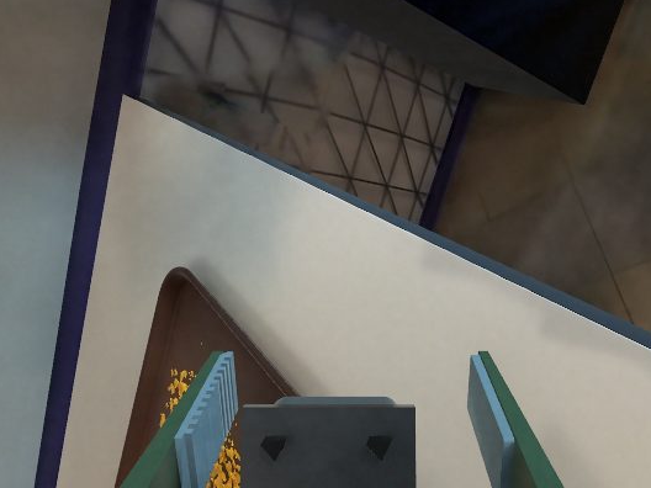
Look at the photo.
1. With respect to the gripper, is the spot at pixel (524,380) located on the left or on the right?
right
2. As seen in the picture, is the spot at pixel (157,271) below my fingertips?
no
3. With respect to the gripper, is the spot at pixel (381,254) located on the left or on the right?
right
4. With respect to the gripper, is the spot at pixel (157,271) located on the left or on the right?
left
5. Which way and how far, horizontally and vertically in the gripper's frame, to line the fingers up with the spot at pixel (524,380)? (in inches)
3.1 in right / 1.0 in down
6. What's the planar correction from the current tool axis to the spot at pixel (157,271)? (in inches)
8.9 in left / 3.6 in down
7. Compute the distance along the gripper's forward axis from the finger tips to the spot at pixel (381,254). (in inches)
4.9 in
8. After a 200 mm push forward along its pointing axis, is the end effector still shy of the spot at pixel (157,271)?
yes
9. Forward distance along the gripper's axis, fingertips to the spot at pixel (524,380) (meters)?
0.041 m
